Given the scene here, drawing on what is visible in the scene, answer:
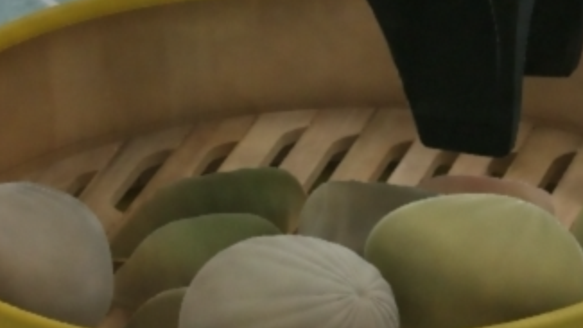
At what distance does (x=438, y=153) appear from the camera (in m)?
1.16

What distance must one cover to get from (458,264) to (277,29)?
17.5 cm

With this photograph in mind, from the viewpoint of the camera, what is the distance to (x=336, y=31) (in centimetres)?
118.0

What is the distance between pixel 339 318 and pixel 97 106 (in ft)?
0.59

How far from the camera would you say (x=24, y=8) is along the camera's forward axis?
4.332 feet

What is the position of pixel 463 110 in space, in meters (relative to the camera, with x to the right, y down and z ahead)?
(0.040, -0.012, 1.078)

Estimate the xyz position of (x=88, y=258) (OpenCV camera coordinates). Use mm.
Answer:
(-45, 21, 1047)

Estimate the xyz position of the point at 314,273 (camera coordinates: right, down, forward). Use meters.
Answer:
(0.005, 0.024, 1.011)

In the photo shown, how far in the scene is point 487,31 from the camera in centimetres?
106.6

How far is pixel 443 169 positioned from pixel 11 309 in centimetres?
21.0

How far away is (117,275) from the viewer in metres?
1.09

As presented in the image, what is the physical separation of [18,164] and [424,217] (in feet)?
0.54

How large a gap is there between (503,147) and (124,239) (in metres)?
0.10

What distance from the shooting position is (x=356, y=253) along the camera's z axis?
42.22 inches

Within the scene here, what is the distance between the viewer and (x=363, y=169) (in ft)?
3.79

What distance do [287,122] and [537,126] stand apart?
2.47 inches

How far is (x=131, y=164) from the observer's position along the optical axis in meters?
1.16

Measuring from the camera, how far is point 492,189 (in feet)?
3.63
